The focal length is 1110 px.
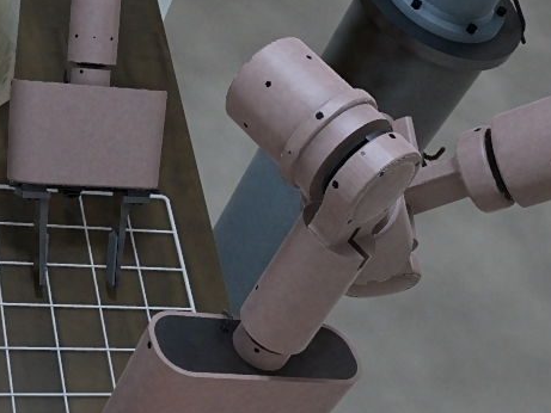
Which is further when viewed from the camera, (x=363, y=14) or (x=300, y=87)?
(x=363, y=14)

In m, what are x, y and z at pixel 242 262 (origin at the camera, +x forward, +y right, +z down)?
(1.397, -0.042, 0.070)

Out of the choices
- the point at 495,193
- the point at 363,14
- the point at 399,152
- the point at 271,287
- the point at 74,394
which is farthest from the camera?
the point at 363,14

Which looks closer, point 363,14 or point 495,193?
point 495,193

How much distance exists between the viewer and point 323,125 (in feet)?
1.974

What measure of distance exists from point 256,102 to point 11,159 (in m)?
0.465

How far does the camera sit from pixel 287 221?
132.2 cm

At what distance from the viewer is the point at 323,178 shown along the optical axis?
61.8 centimetres

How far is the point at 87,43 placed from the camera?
1027 millimetres

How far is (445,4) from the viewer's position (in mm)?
1131

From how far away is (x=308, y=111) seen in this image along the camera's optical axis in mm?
608

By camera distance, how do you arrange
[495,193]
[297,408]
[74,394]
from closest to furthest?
[297,408], [495,193], [74,394]

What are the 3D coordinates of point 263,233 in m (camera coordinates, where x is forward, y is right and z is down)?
(1.353, -0.015, 0.033)

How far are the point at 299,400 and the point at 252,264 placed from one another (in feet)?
2.252

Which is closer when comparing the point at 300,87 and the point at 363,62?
the point at 300,87

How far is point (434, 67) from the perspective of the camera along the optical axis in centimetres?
115.1

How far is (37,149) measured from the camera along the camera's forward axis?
1015mm

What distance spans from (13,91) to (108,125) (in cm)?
9.4

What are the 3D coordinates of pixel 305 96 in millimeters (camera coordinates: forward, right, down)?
(612, 16, -60)

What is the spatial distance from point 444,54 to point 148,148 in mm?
305

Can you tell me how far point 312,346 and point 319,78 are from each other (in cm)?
19.0

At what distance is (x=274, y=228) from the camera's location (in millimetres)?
1339
